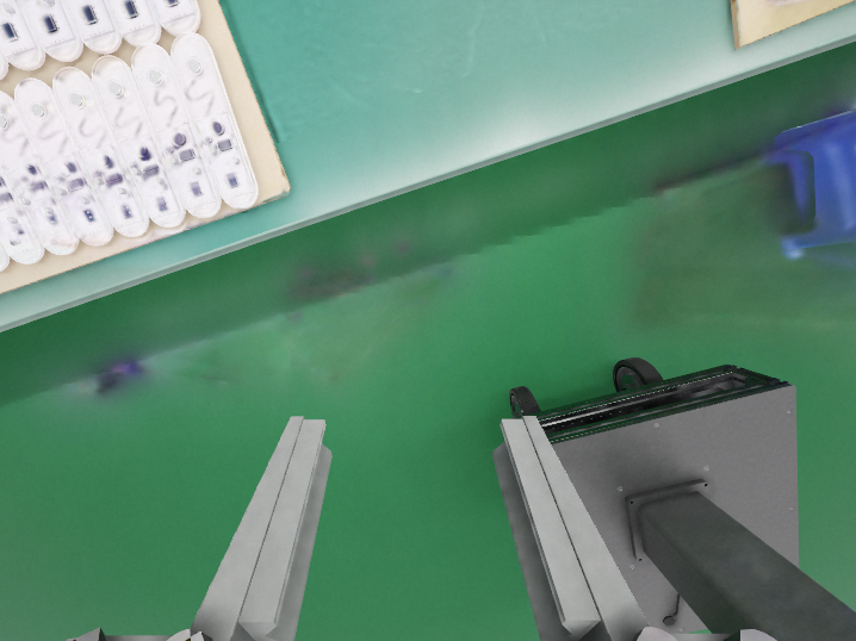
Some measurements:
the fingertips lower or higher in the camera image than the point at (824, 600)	Higher
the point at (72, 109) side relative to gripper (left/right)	Left
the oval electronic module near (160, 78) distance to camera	28.1 centimetres
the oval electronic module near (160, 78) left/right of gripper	Left
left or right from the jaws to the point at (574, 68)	Right
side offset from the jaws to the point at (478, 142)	6.8 centimetres right
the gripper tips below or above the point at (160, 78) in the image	Below
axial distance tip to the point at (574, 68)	29.3 centimetres
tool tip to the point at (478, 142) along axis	27.1 centimetres
